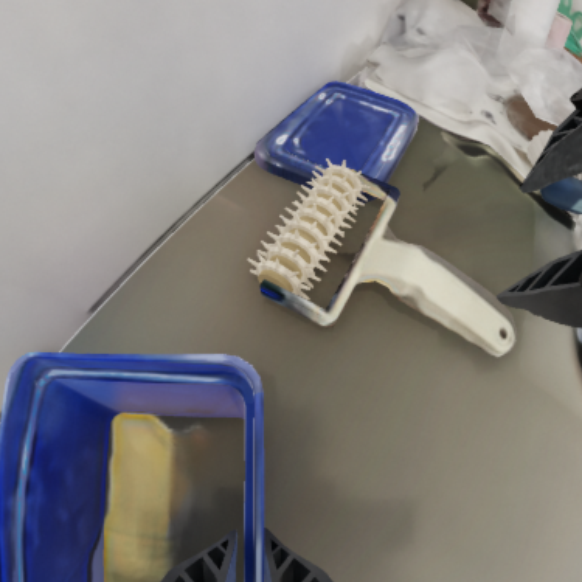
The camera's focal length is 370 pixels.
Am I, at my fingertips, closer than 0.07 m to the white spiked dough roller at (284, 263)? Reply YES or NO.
NO
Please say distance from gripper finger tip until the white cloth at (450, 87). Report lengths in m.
Measured from the fingertips, the white cloth is 0.419 m away.
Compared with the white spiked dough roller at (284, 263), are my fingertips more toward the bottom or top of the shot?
The fingertips are closer to the bottom edge than the white spiked dough roller at (284, 263).
